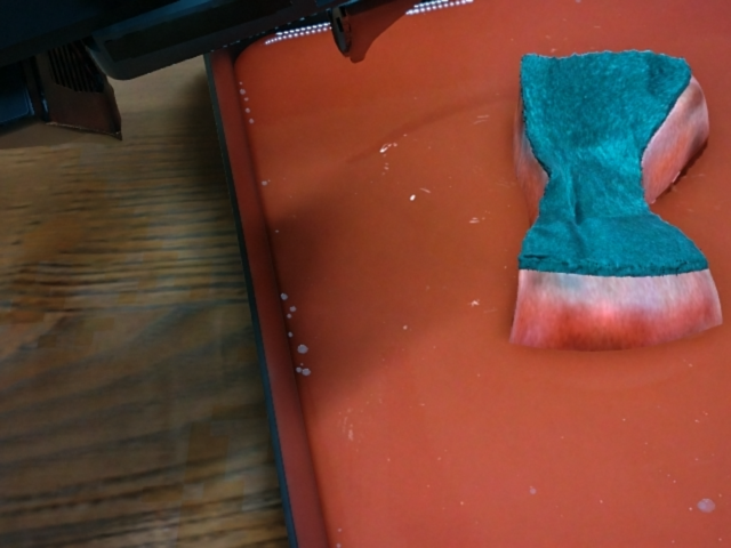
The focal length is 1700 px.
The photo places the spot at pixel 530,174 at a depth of 0.456 m.
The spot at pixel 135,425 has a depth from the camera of 0.430 m.
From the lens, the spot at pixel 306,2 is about 0.338 m away.
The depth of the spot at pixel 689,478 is 0.386 m.
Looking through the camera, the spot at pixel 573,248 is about 0.412 m away.
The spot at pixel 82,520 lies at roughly 0.410 m from the camera.
